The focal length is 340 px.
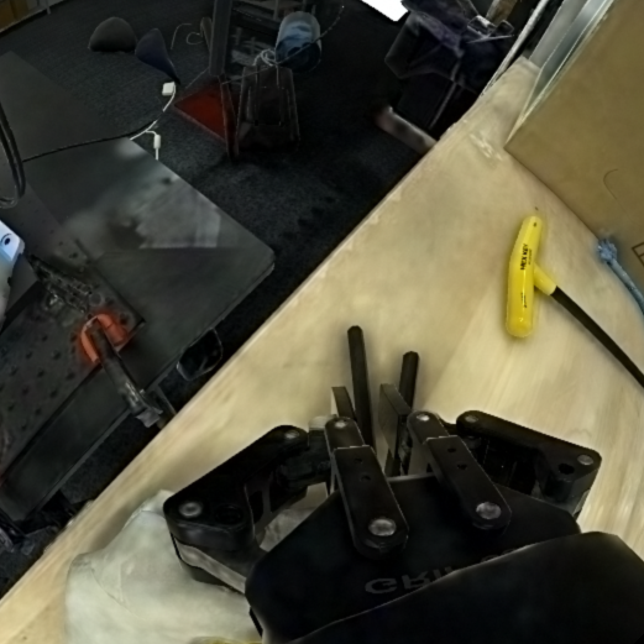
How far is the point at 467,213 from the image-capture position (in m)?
0.27

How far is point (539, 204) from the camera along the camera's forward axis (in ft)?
1.01

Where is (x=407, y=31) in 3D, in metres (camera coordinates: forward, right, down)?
(0.967, 0.378, -1.155)

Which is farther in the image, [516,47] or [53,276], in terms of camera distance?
[516,47]

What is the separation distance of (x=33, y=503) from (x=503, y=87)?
867 mm

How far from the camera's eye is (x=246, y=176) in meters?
1.31

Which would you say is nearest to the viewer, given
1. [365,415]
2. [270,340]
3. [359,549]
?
[359,549]

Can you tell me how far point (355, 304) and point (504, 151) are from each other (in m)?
0.31

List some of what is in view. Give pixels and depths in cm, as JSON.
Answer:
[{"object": "blue cord", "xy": [606, 255], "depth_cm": 29.5}, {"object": "yellow wrench", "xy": [527, 279], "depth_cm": 22.8}]

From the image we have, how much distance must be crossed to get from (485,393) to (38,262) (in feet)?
1.37

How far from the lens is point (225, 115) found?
1.34 meters

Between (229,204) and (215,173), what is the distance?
7.47 inches

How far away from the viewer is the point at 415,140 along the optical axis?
1.59m

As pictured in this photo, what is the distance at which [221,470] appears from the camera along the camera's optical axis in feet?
0.29

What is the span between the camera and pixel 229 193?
1.26 m

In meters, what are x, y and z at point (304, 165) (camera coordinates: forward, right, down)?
(1.408, -0.071, -0.710)

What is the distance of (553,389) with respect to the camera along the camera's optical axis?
227 millimetres

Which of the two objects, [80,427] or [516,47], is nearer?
[80,427]
